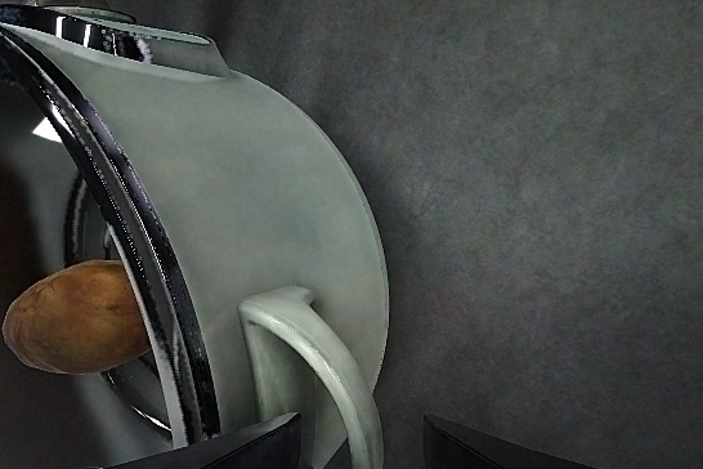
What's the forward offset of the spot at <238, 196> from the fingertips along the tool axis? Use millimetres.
16 millimeters

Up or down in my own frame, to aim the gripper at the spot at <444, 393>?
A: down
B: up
A

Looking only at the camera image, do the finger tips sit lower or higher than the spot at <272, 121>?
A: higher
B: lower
B

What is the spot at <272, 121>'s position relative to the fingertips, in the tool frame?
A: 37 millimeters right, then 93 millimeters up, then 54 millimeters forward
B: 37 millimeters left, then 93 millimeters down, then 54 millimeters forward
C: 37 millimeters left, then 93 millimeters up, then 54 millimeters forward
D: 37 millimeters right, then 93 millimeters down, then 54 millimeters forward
C

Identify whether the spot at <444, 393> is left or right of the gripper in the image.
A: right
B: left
A

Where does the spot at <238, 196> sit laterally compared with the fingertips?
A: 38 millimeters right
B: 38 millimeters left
B

